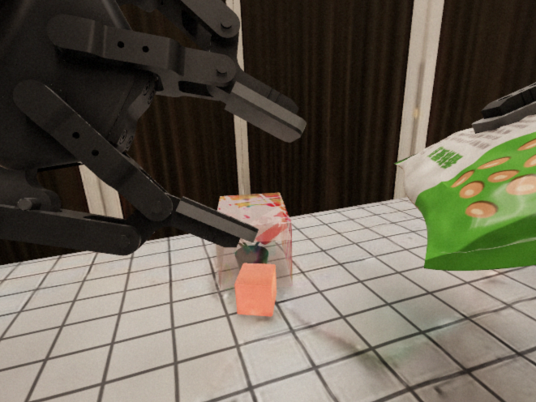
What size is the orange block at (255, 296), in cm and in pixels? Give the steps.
Actual span ≈ 4.7 cm
Edge pixels: (255, 263), (255, 315)
Span in pixels = 315 - 263 = 52 px
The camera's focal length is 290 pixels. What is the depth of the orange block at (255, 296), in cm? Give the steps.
Distance from the camera = focal length × actual span / span in pixels = 290 × 4.7 / 52 = 26.2 cm
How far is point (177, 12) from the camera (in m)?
0.129
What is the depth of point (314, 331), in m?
0.238
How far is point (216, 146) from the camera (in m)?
0.904
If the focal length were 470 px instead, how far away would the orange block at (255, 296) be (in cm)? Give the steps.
Distance from the camera = focal length × actual span / span in pixels = 470 × 4.7 / 52 = 42.5 cm
